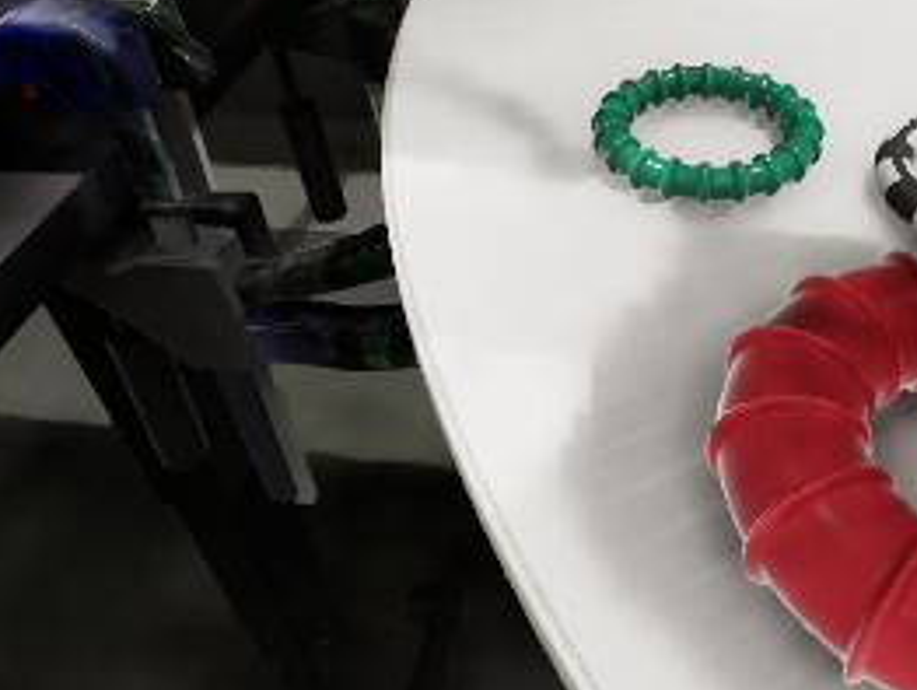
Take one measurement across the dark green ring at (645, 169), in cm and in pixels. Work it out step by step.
Real size ≈ 6.2 cm
Edge pixels: (595, 134), (825, 134)
Size in the image = 825 - 595 = 230 px
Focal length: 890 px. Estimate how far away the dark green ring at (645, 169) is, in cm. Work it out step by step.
Depth = focal length * real size / size in the image = 890 * 6.2 / 230 = 24.0 cm
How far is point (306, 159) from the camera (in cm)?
56.7
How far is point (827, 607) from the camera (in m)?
0.129
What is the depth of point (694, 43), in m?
0.303
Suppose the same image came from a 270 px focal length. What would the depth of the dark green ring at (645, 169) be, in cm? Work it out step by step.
Depth = focal length * real size / size in the image = 270 * 6.2 / 230 = 7.3 cm
